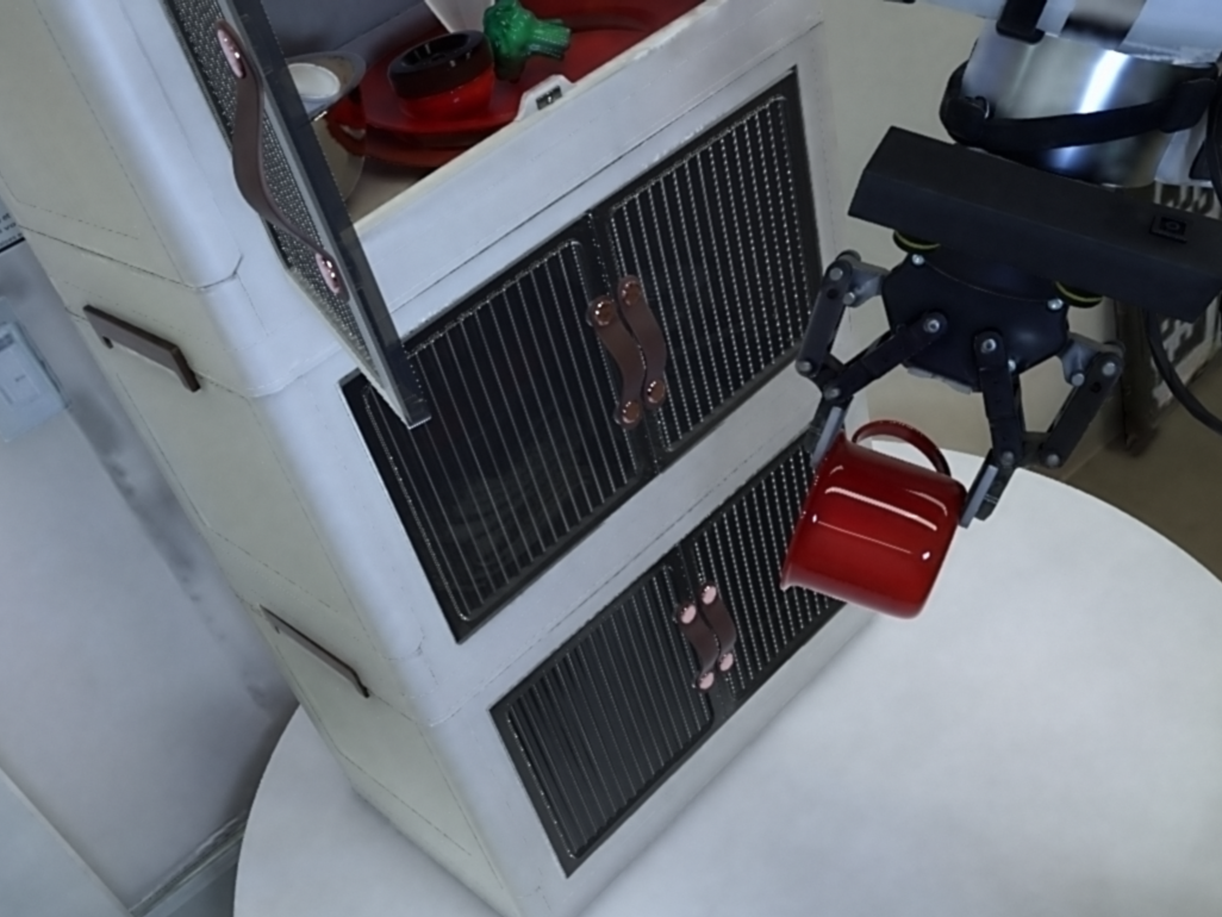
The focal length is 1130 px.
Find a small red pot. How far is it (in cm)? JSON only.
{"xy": [472, 92], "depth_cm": 74.8}
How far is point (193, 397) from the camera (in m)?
0.673
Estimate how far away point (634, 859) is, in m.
0.945
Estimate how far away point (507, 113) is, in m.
0.730
